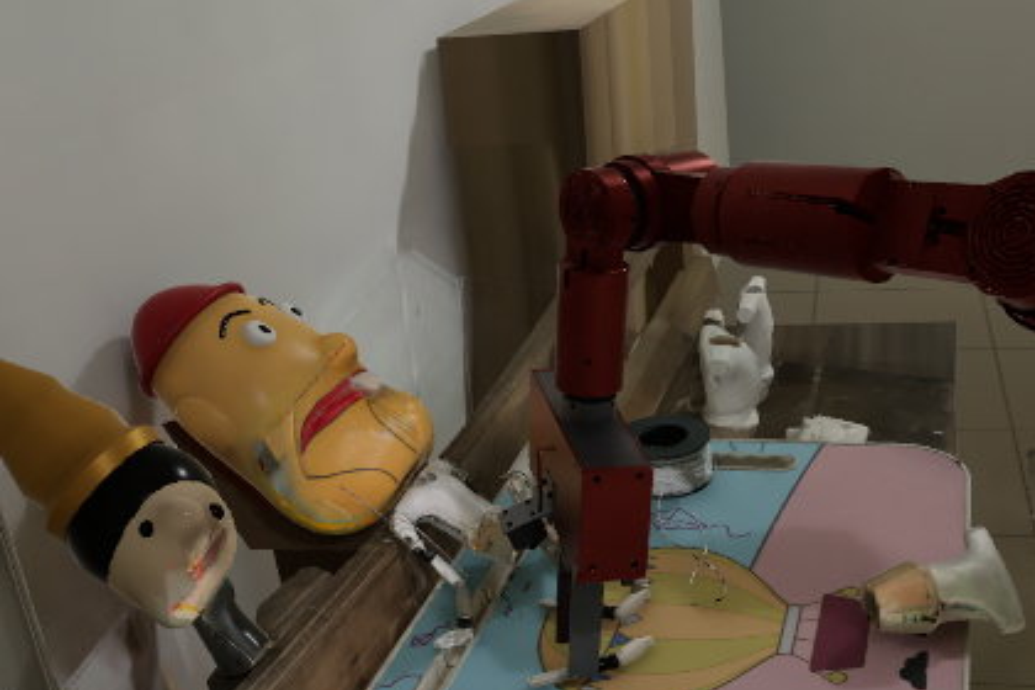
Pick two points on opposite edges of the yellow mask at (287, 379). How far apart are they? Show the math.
Real size ~ 13.2 cm
Edges: (221, 460), (328, 332)
Apparent size = sqrt((328 - 221)**2 + (460 - 332)**2) = 167 px
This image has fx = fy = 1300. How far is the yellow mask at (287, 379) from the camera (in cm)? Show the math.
Depth = focal length * real size / apparent size = 1300 * 13.2 / 167 = 102.8 cm
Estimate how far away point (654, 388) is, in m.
1.740
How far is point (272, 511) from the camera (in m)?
1.039
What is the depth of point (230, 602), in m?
0.857
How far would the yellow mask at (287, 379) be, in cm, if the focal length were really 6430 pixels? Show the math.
Depth = focal length * real size / apparent size = 6430 * 13.2 / 167 = 508.2 cm
